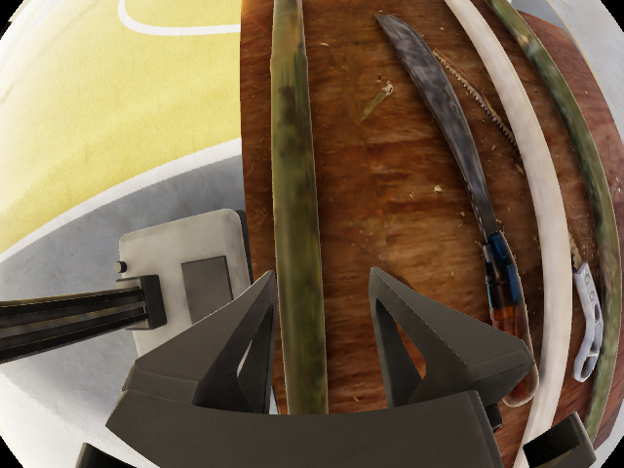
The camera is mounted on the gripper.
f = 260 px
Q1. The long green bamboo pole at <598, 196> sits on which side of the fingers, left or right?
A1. right

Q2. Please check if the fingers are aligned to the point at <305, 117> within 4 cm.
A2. no

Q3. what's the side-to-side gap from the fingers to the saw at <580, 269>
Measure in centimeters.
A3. right by 23.7

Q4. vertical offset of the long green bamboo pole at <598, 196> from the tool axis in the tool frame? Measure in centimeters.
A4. up by 4.2

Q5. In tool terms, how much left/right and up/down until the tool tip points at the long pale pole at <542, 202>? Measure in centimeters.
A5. right by 16.1 and up by 3.0

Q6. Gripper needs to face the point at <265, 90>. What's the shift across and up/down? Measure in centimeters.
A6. left by 3.9 and up by 8.5

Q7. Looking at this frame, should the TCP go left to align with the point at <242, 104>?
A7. yes

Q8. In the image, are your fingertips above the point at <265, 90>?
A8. no

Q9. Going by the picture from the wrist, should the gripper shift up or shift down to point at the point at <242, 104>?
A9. up

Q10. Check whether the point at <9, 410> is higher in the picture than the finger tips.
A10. no

